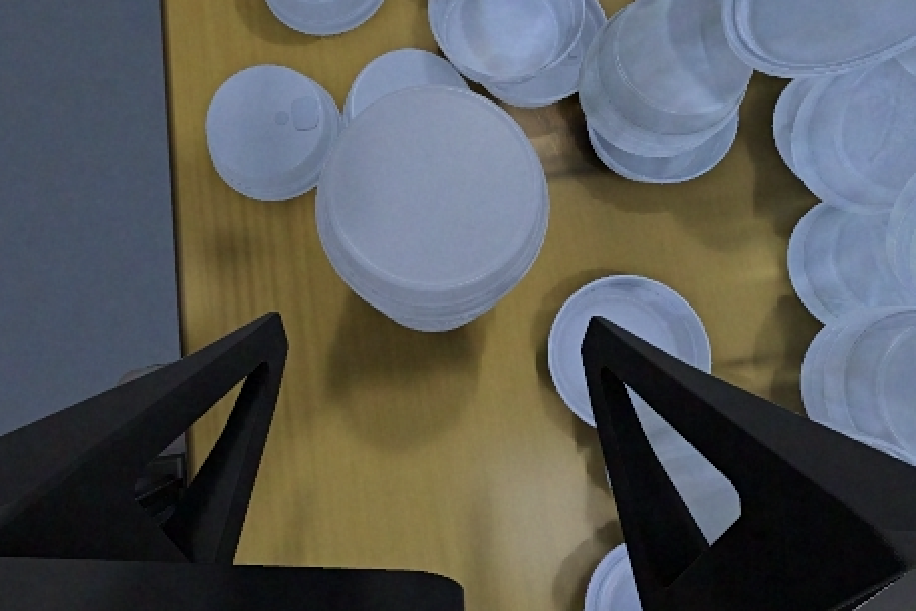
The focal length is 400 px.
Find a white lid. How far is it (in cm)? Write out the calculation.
Position in the image: (661, 103)
Opposite edges: (629, 4), (694, 148)
Apparent size = sqrt((694 - 629)^2 + (148 - 4)^2) = 158 px
Real size ≈ 8.0 cm
Distance from the camera = focal length * real size / apparent size = 400 * 8.0 / 158 = 20.3 cm
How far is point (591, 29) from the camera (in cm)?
24.2
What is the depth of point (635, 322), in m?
0.230
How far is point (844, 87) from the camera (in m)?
0.199
